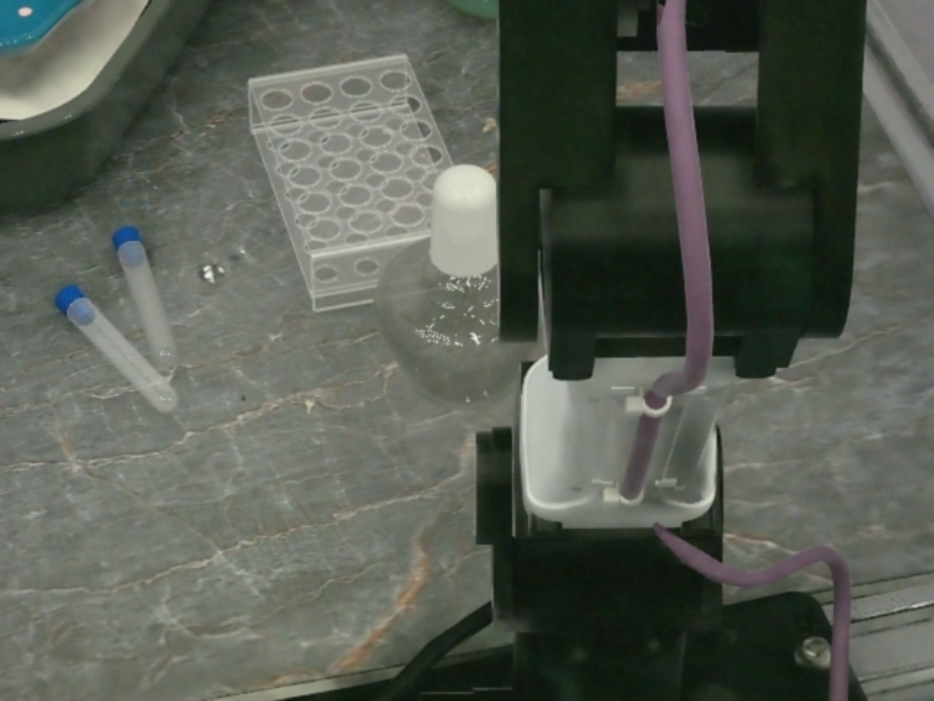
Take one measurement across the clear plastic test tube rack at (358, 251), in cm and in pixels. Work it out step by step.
Physical span: about 8.2 cm
Opposite edges: (277, 201), (443, 143)
Apparent span = sqrt((443 - 277)^2 + (201 - 143)^2) = 176 px
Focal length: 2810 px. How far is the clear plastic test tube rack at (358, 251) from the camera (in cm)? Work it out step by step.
Depth = focal length * physical span / apparent span = 2810 * 8.2 / 176 = 130.9 cm
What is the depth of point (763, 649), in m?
1.07
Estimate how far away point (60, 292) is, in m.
1.24
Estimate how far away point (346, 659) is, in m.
1.10
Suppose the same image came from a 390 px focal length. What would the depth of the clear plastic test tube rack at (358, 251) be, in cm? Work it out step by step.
Depth = focal length * physical span / apparent span = 390 * 8.2 / 176 = 18.2 cm
